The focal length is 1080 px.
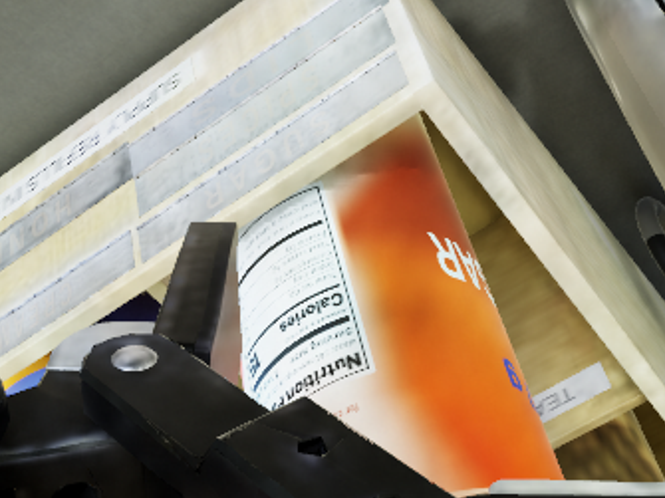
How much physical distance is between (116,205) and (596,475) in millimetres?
217

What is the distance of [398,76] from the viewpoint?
282mm

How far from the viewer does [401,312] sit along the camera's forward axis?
0.270 metres

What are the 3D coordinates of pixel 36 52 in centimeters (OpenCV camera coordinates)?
(-9.4, -6.3, 34.5)

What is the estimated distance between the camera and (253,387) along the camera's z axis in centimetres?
28.6

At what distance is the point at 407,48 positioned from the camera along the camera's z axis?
0.937 feet

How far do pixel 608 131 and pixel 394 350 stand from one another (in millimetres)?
201

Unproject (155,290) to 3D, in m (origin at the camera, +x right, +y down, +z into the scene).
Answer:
(-0.051, 0.012, 0.314)

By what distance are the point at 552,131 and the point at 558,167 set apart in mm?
14

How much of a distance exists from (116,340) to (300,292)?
0.546ft

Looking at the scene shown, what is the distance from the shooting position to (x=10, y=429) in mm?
112

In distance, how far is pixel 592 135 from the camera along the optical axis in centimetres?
42.5

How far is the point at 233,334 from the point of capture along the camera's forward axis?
14.6 cm

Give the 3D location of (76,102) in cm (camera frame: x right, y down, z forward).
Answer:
(-8.6, -4.9, 36.2)

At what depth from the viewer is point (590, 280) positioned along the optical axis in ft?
1.069

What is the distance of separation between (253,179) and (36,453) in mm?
191

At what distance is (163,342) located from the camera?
0.380 ft
